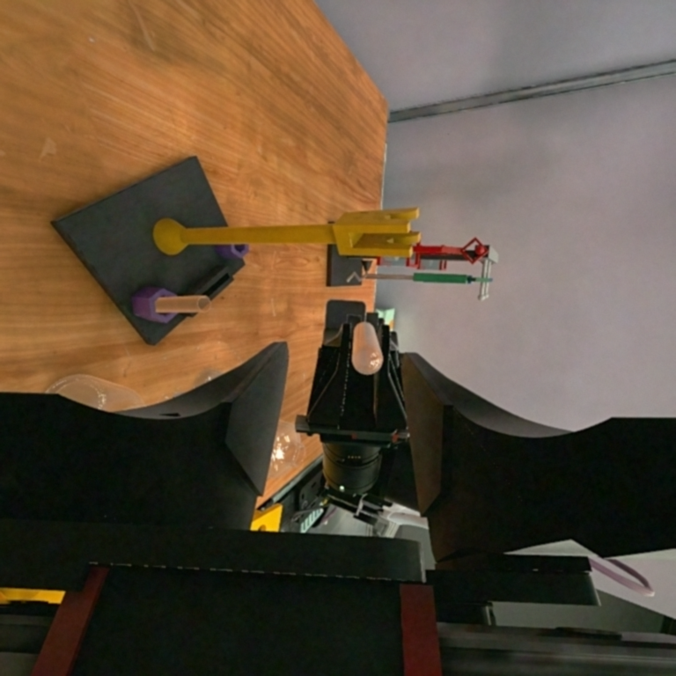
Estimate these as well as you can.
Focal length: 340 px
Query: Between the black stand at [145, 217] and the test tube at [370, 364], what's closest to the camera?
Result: the test tube
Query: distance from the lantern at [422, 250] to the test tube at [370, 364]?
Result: About 0.352 meters.
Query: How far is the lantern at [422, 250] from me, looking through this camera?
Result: That's 0.444 meters.
